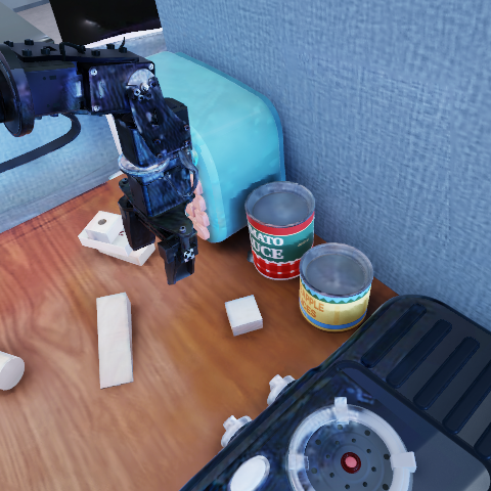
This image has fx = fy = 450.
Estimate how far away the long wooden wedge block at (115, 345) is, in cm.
45.5
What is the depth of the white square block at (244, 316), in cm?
43.7
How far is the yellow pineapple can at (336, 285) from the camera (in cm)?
42.0
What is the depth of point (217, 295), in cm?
47.1
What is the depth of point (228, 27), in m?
0.458
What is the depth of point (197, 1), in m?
0.478
